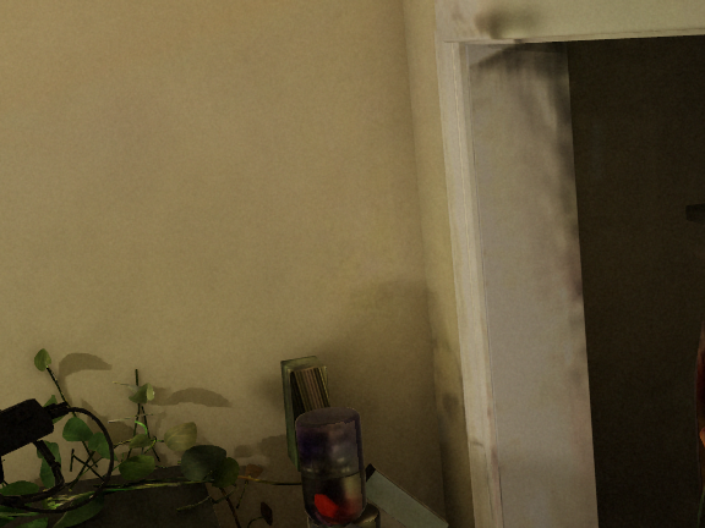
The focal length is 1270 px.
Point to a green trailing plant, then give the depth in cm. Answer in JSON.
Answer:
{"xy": [216, 460], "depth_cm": 165.0}

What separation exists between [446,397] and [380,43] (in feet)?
1.633

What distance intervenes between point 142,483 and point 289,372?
0.243 metres

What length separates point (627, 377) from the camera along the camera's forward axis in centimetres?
189.0

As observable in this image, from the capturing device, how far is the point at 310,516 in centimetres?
160.3

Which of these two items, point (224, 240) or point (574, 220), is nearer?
point (574, 220)

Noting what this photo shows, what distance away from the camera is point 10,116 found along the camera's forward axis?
1.630 meters

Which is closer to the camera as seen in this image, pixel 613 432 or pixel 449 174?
pixel 449 174

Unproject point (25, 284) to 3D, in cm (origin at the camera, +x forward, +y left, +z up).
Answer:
(166.6, 43.3, -2.7)

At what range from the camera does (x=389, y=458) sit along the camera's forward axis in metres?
1.823

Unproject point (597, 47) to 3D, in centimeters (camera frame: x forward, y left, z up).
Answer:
(180.0, -34.6, 30.6)

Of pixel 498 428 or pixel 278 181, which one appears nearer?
pixel 498 428

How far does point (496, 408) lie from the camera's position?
156.2cm

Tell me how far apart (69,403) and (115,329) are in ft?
0.391

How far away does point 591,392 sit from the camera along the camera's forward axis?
1.881 m

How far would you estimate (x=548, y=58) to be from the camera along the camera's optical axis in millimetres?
1510

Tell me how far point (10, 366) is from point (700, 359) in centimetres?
91.5

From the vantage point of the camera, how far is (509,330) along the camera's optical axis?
61.05 inches
